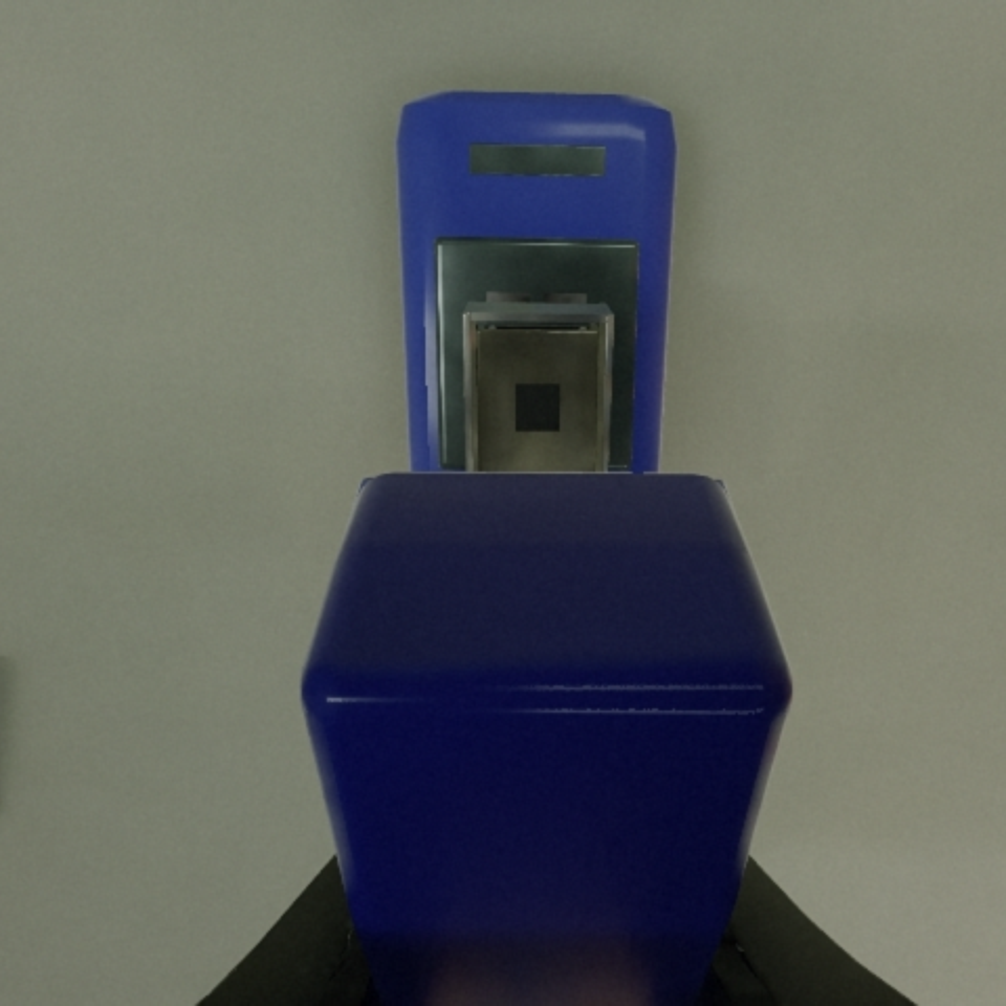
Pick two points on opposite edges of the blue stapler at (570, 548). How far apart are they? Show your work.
True span ≈ 2.0 cm
Edges: (340, 548), (750, 548)
Span in the image = 750 − 340 = 410 px
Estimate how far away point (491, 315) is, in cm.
8.6
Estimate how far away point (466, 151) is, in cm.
10.3
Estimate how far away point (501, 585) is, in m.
0.041
